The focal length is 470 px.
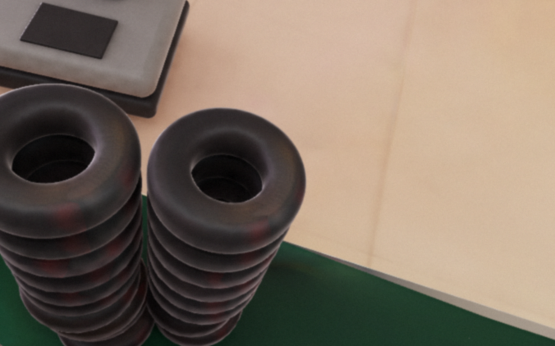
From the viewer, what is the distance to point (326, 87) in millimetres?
1614

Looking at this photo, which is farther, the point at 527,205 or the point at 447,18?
the point at 447,18

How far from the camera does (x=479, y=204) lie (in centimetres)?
147.9

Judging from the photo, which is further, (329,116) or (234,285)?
(329,116)

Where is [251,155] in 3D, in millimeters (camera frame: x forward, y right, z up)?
(218, -12, 8)

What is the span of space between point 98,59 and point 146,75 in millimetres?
123

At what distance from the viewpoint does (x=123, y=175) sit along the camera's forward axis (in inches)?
7.43

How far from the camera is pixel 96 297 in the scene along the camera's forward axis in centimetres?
24.8

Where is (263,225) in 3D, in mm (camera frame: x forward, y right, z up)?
(190, -5, -21)

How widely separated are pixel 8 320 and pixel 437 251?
1204mm

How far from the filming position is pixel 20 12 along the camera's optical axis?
122.7 centimetres

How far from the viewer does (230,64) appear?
5.156ft

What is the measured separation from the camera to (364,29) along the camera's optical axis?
6.031ft

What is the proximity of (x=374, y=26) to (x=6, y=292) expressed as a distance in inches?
68.98

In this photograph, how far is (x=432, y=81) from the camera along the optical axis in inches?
69.15

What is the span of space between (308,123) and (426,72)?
579mm

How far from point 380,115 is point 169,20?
738mm

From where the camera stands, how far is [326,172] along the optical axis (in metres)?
1.41

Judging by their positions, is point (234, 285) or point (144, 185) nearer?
point (234, 285)

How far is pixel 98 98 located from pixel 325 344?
0.27 m

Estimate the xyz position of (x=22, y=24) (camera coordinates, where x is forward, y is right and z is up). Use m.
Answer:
(1.208, -0.645, 0.377)

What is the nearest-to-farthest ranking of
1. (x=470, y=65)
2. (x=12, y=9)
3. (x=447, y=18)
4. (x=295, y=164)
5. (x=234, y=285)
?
1. (x=295, y=164)
2. (x=234, y=285)
3. (x=12, y=9)
4. (x=470, y=65)
5. (x=447, y=18)

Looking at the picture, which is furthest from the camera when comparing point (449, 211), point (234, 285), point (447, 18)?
point (447, 18)
